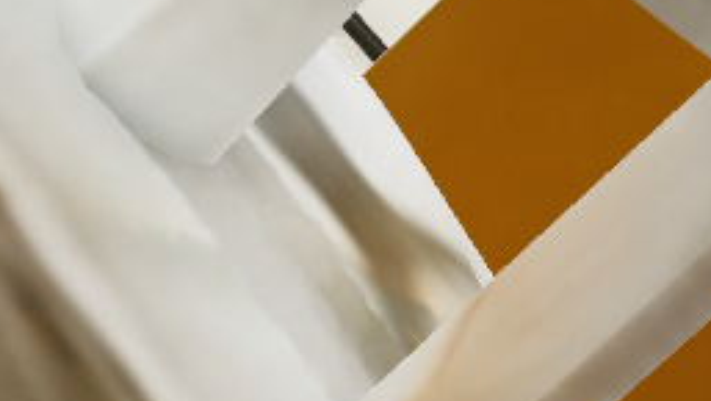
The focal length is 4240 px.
<question>Depth check: which is nearer the camera, pixel (466, 214) or pixel (148, 264)? Answer in a sentence.</question>
<answer>Pixel (148, 264) is closer.</answer>
<question>Pixel (690, 374) and pixel (374, 197): which of them is farther from the lens? Answer in a sentence.</question>
<answer>Pixel (690, 374) is further.</answer>
<question>depth from camera for pixel (123, 23)
Tell me briefly.</question>
<answer>52.5 cm or so.</answer>
